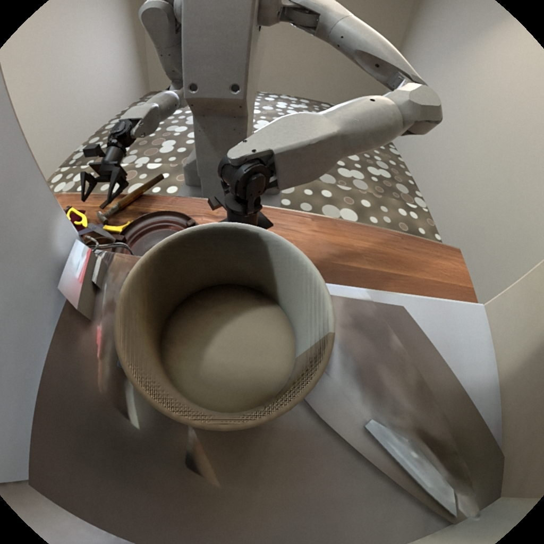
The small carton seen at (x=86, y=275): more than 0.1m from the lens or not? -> Yep
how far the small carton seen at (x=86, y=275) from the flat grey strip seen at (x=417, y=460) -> 0.471m
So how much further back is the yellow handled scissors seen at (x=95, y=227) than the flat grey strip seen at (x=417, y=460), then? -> 0.380m
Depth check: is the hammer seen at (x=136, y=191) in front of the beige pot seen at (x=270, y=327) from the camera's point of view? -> Nope
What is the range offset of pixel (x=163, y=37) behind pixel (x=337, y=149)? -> 0.103m
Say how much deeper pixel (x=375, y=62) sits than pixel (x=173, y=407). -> 0.247m
